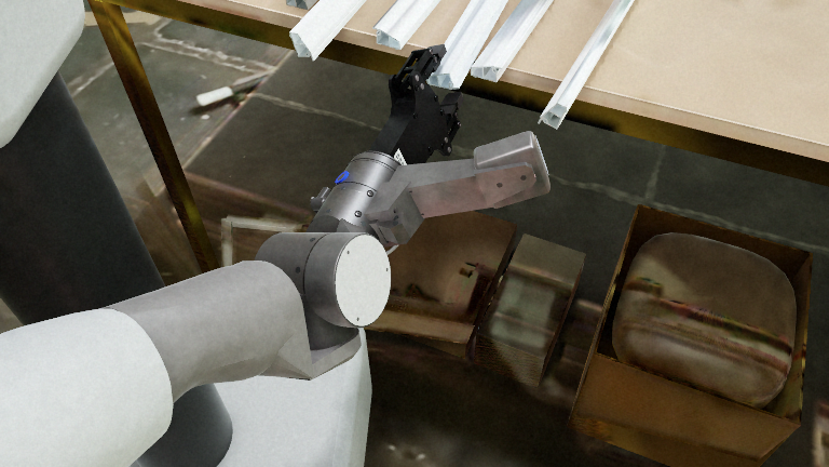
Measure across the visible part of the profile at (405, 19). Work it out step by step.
True span ≈ 3.6 cm
Edges: (390, 7), (417, 29)
Span in pixels = sqrt((417 - 390)^2 + (29 - 7)^2) = 35 px
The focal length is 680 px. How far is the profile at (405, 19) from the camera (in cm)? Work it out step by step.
Distance = focal length * true span / span in pixels = 680 * 3.6 / 35 = 69.9 cm
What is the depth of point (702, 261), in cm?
110.8
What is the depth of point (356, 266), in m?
0.467
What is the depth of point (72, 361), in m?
0.293
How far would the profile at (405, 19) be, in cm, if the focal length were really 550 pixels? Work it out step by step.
Distance = focal length * true span / span in pixels = 550 * 3.6 / 35 = 56.6 cm
